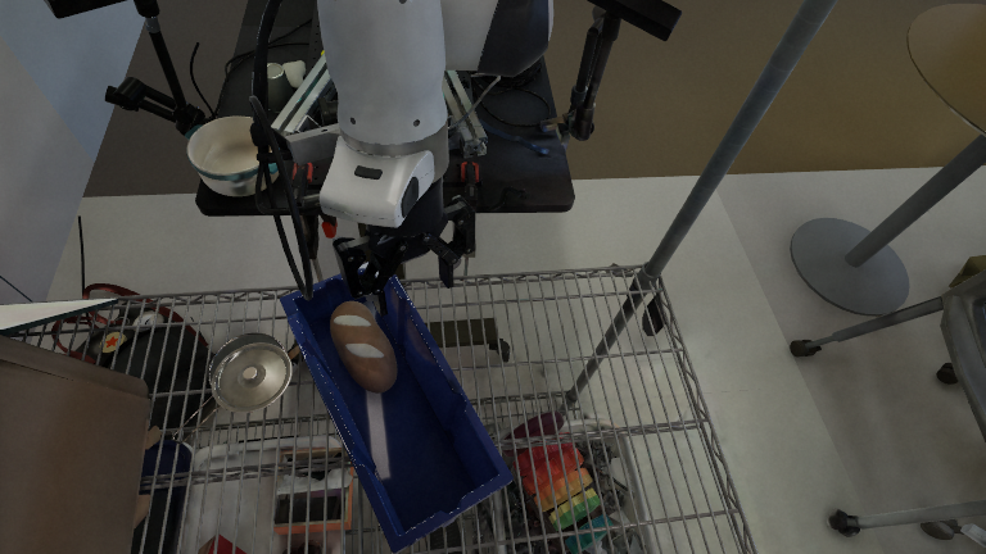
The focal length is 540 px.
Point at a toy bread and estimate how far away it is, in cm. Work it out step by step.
Pixel: (375, 366)
Opposite edges: (338, 306), (388, 389)
Span in the image = √((388 − 338)² + (389 − 306)²) = 97 px
Real span ≈ 13.4 cm
Depth = focal length × real span ÷ span in the image = 540 × 13.4 ÷ 97 = 74.6 cm
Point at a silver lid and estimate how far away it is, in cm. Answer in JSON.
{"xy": [235, 381], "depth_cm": 68.5}
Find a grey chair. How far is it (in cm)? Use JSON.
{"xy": [962, 334], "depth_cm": 122.5}
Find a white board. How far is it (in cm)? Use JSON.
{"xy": [62, 309], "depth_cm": 67.1}
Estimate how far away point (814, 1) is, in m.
0.485
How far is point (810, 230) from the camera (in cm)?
191.0
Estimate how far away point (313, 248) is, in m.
0.883
